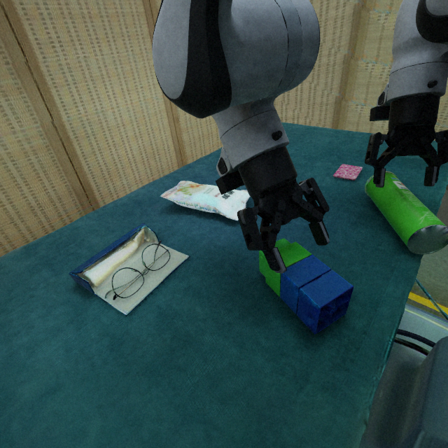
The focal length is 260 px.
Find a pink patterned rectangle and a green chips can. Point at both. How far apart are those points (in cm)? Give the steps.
Pink patterned rectangle: at (351, 171), depth ≈ 74.5 cm
Green chips can: at (417, 225), depth ≈ 45.1 cm
Difference across the image ≈ 15.6 cm
Depth difference = 74.5 - 45.1 = 29.4 cm
Distance = √(difference across the image² + depth difference²) = √(15.6² + 29.4²) = 33.3 cm
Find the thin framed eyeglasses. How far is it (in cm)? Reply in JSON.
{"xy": [155, 259], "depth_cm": 49.9}
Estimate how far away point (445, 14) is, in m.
0.334
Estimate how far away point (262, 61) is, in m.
0.241
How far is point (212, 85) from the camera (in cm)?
22.5
